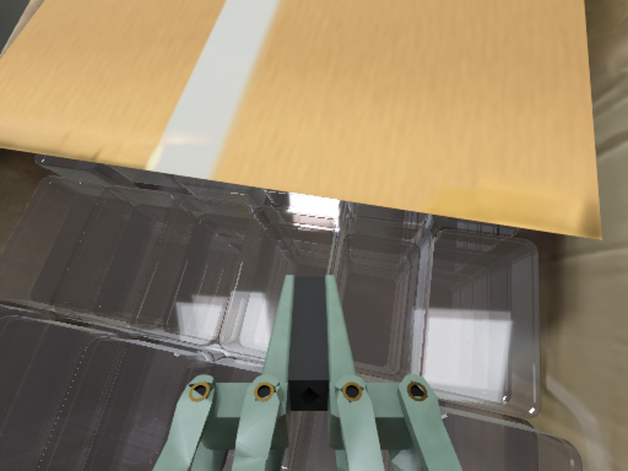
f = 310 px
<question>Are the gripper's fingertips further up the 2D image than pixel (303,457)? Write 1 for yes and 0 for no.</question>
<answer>1</answer>
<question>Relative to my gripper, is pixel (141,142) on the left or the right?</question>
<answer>Left</answer>
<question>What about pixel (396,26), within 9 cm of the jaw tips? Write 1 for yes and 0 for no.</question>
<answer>0</answer>
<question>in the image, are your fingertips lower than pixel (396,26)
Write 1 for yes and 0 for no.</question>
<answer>1</answer>
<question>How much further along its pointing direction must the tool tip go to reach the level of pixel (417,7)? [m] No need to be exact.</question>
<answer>0.19 m</answer>
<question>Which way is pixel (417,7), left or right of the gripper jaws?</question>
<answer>Right</answer>
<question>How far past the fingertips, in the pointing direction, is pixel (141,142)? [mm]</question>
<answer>114 mm</answer>
